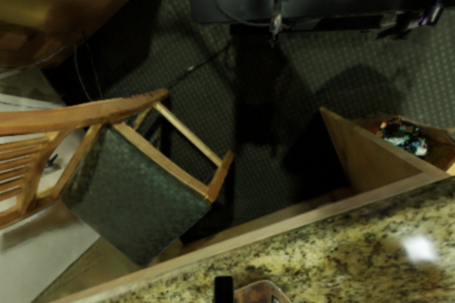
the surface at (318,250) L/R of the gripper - Right.
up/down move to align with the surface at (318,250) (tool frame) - 7.1 cm down.
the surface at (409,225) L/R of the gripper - Right.
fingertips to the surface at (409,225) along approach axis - 15.4 cm.
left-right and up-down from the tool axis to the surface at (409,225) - 25.3 cm right, 1.7 cm down.
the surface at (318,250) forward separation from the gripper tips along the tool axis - 18.5 cm.
